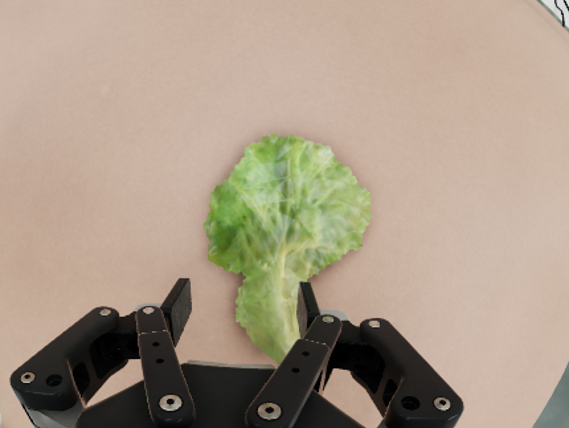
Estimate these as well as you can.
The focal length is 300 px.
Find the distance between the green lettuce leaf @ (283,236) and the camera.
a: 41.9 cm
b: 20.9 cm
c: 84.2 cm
b: 20.9 cm
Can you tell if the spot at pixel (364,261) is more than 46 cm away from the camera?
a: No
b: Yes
a: No
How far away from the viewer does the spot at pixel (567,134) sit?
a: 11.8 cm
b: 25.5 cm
b: 25.5 cm
